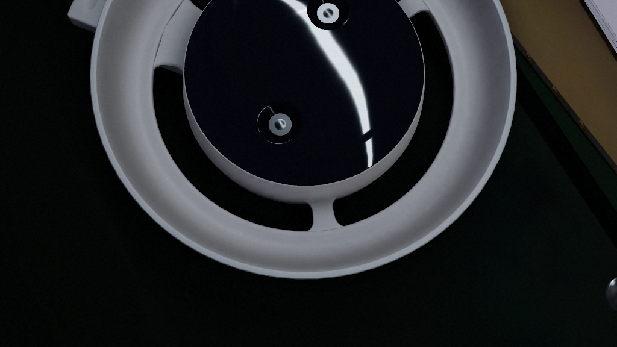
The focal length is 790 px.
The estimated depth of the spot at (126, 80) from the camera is 288 millimetres.
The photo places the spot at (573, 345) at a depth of 286 millimetres.
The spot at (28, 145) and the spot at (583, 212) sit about 211 millimetres from each other.
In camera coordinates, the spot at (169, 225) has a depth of 260 millimetres.
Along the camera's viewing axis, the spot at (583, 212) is 298 millimetres out.
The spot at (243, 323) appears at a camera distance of 285 millimetres.
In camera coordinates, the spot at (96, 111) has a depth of 268 millimetres.
